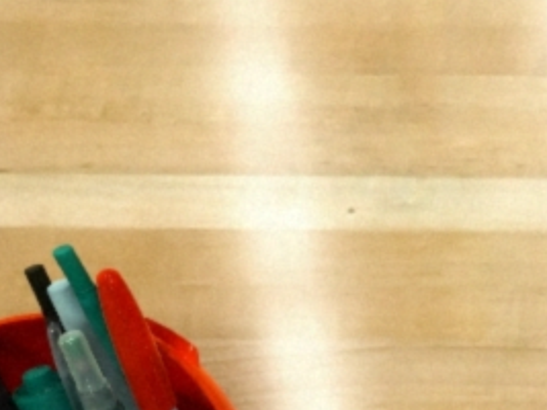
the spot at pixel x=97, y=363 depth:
9.1 in
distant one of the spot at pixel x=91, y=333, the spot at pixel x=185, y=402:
the spot at pixel x=185, y=402
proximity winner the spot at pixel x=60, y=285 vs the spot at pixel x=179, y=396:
the spot at pixel x=60, y=285
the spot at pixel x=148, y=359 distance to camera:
8.6 in
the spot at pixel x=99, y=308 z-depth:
8.8 in
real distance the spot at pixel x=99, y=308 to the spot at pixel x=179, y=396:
3.7 in
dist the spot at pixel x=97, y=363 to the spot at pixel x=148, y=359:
0.9 in
